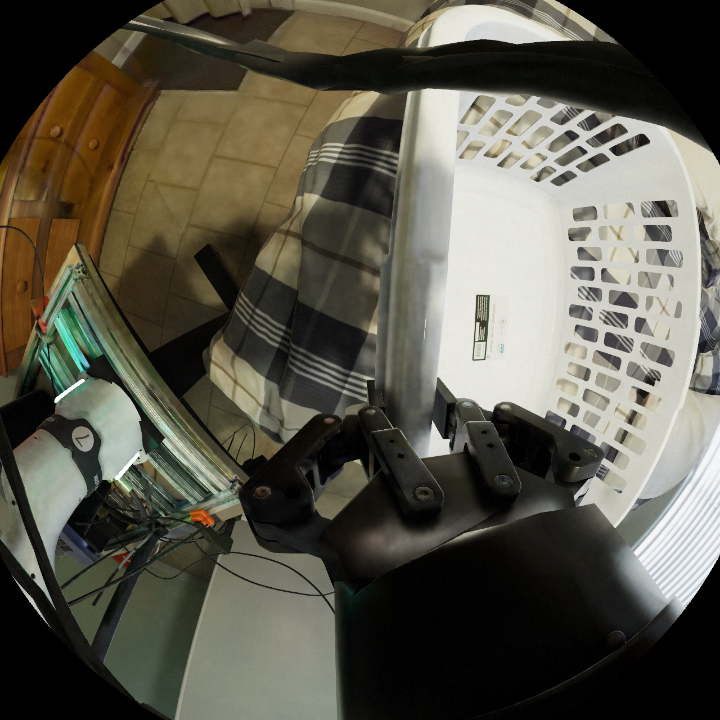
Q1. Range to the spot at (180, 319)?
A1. approx. 1042 millimeters

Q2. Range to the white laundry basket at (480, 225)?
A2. approx. 354 millimeters

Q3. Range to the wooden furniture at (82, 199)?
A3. approx. 622 millimeters

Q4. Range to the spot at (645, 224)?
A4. approx. 208 millimeters

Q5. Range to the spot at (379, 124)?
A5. approx. 314 millimeters

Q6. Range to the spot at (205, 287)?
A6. approx. 1009 millimeters

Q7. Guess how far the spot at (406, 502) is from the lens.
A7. approx. 68 millimeters

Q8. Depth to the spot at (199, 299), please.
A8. approx. 1023 millimeters

